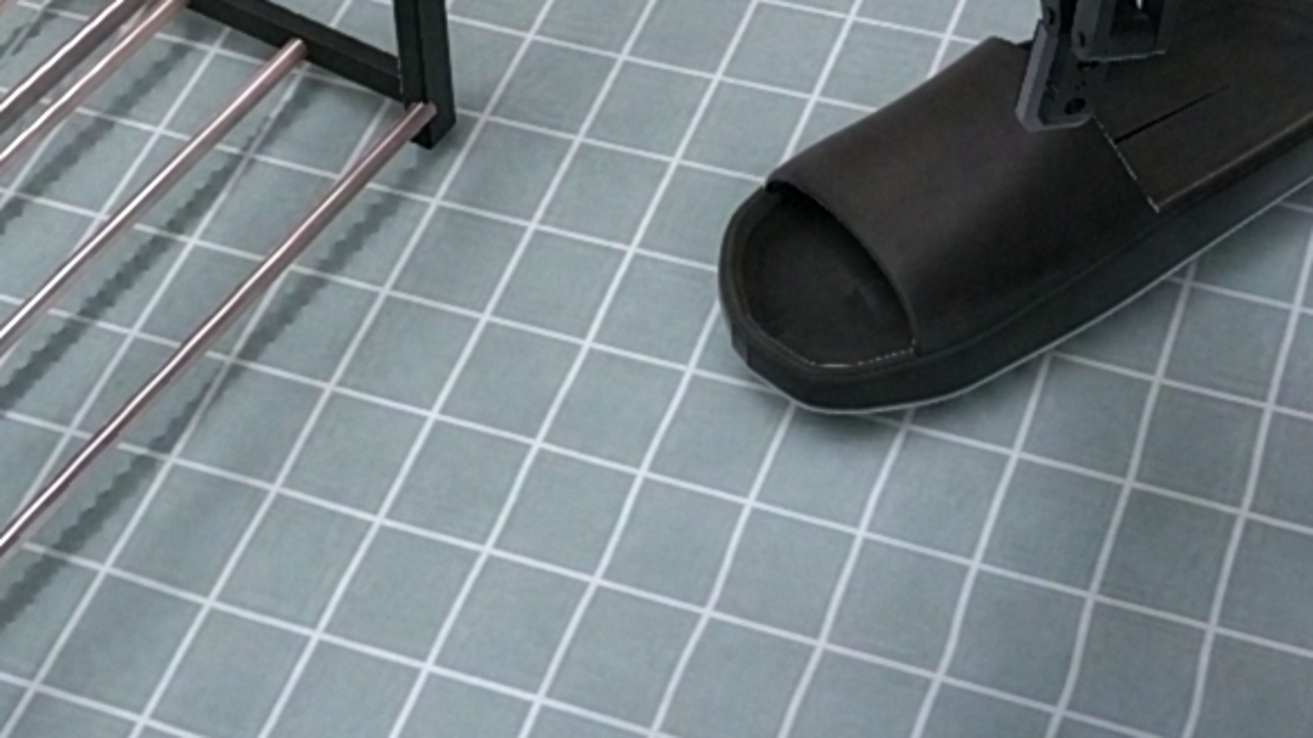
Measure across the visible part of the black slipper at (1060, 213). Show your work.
Real size: about 10.4 cm
Endpoints: (964, 53), (1118, 308)
Apparent size = sqrt((1118 - 964)^2 + (308 - 53)^2) = 298 px
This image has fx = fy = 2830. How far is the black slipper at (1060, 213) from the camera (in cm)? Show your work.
Depth = focal length * real size / apparent size = 2830 * 10.4 / 298 = 98.8 cm
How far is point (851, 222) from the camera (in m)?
0.966
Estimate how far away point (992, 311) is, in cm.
95.2
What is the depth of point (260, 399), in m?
0.980
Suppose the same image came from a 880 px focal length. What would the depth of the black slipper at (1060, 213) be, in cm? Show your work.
Depth = focal length * real size / apparent size = 880 * 10.4 / 298 = 30.7 cm
